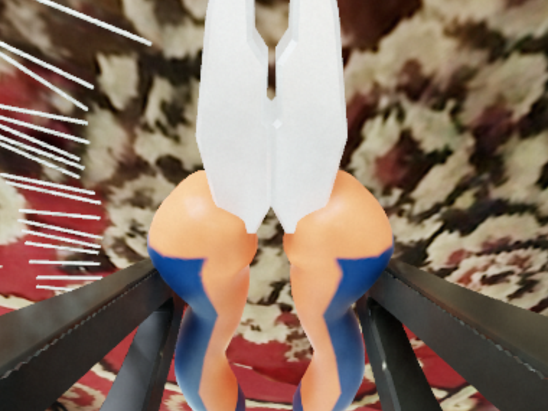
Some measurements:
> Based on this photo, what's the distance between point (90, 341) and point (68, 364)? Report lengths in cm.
0.4 centimeters
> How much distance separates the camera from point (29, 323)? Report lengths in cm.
That's 4.0 centimeters.
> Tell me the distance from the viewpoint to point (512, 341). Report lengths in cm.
It's about 3.7 centimeters away.
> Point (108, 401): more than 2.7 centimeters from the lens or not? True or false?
True
